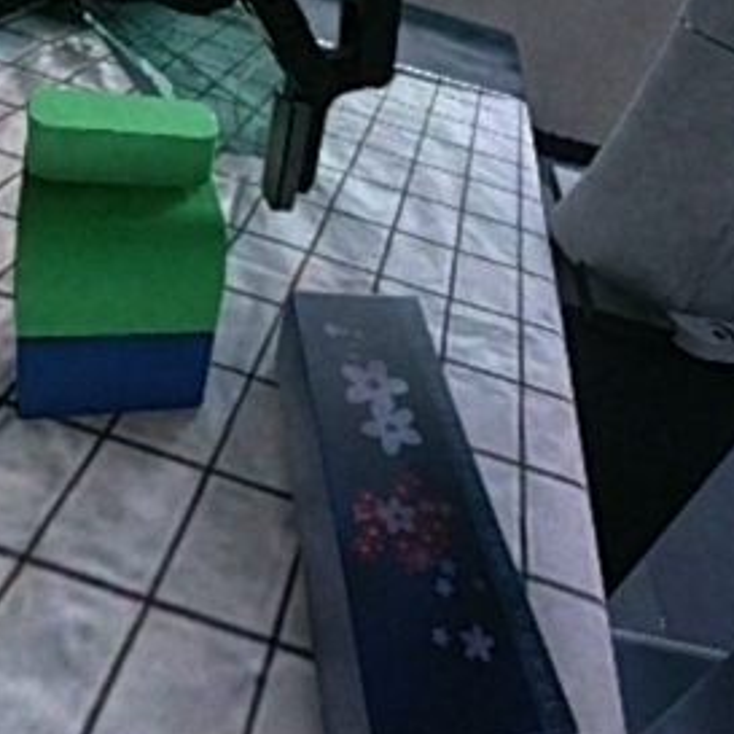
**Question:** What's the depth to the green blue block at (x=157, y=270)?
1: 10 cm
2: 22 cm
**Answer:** 2

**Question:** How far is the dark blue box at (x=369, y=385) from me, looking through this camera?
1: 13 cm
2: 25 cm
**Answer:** 2

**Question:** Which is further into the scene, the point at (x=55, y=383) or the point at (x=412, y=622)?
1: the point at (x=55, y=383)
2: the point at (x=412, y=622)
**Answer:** 1

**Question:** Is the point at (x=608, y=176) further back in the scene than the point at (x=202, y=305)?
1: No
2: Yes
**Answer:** 2

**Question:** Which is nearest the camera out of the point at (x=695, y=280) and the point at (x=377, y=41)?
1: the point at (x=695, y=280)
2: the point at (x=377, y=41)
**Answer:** 2

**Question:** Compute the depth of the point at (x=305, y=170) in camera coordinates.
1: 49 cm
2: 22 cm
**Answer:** 2

